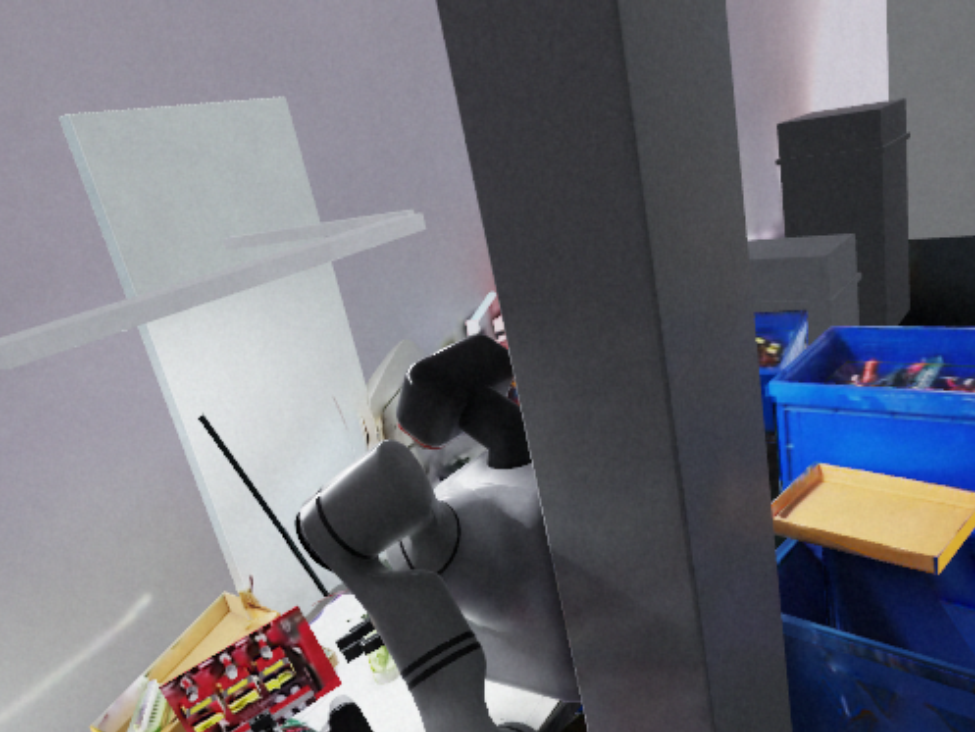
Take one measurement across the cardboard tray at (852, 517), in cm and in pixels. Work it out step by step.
Real size ~ 33.1 cm
Edges: (775, 499), (968, 534)
Size in the image = sqrt((968 - 775)**2 + (534 - 499)**2) = 196 px
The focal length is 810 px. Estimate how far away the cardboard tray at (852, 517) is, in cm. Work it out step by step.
Distance from the camera = focal length * real size / size in the image = 810 * 33.1 / 196 = 136.8 cm
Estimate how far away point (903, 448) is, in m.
1.56
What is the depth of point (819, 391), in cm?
160.0
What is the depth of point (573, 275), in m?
0.66
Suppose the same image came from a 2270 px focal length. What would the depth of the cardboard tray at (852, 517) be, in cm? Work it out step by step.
Distance from the camera = focal length * real size / size in the image = 2270 * 33.1 / 196 = 383.4 cm
